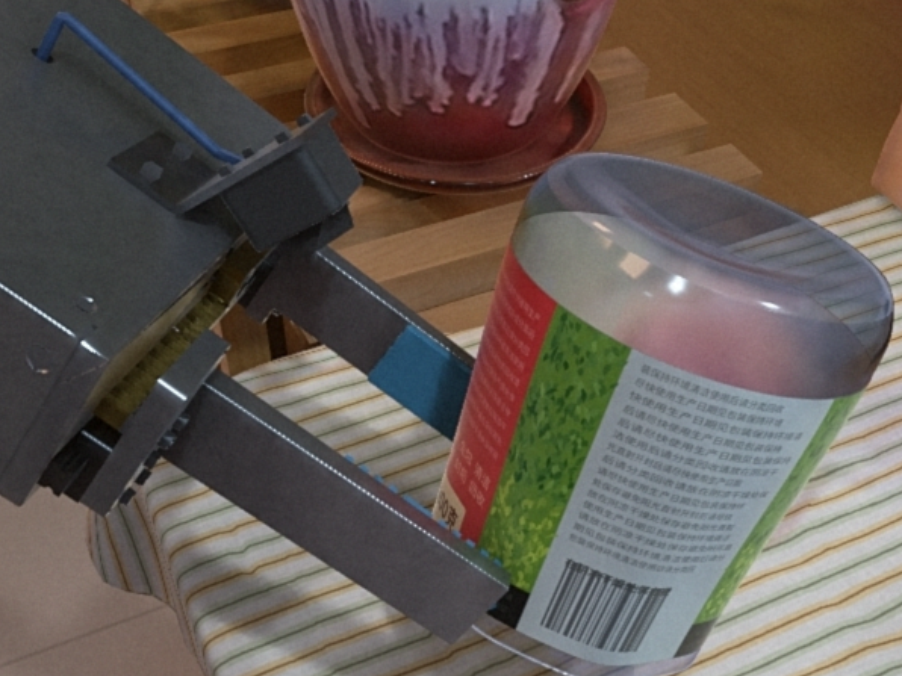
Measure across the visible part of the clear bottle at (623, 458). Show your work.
Actual size ≈ 12.5 cm
Edge pixels: (533, 660), (744, 187)
Size in the image = √((744 - 533)² + (660 - 187)²) = 518 px
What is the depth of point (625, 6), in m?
1.233
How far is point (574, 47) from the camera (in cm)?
47.4
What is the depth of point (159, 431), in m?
0.206
